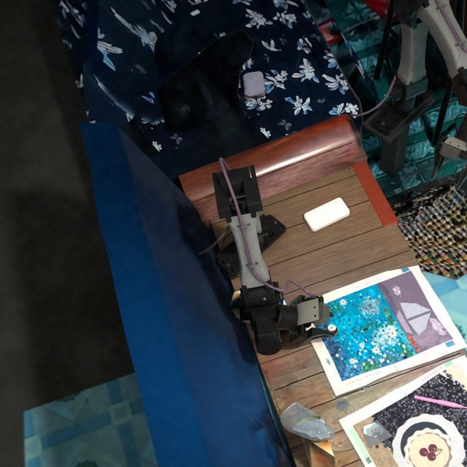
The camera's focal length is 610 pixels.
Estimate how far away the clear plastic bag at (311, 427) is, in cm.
129.8
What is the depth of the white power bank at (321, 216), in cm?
167.4
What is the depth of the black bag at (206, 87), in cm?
183.5
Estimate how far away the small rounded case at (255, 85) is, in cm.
191.7
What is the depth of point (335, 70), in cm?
192.5
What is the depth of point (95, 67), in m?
2.073
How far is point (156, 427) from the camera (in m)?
1.009
